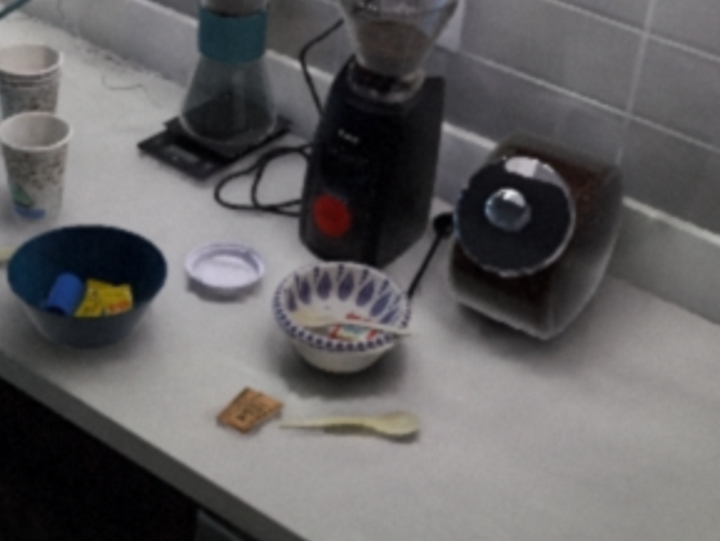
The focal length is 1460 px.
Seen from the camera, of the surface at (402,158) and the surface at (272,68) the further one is the surface at (272,68).
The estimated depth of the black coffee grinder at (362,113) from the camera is 1.6 meters.
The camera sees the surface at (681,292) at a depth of 1.7 meters.
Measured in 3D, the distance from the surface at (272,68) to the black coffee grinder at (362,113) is 0.3 meters.
